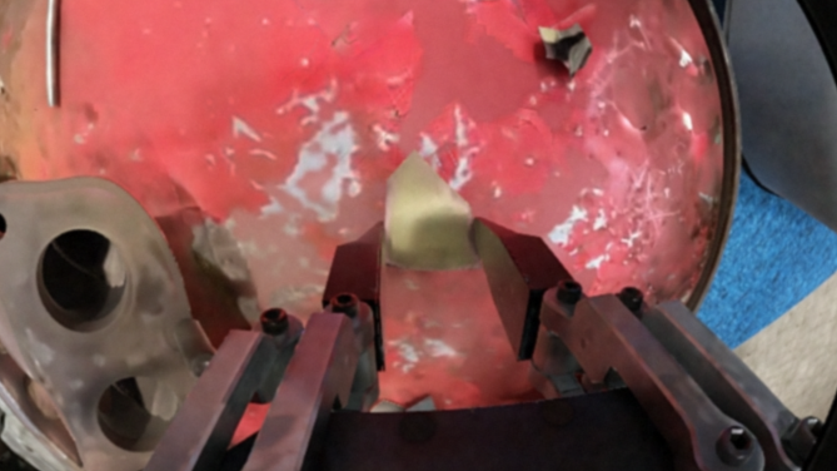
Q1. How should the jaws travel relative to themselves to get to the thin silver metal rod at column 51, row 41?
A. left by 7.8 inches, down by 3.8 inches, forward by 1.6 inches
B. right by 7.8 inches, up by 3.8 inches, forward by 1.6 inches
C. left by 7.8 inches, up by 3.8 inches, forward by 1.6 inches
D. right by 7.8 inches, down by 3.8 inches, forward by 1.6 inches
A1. C

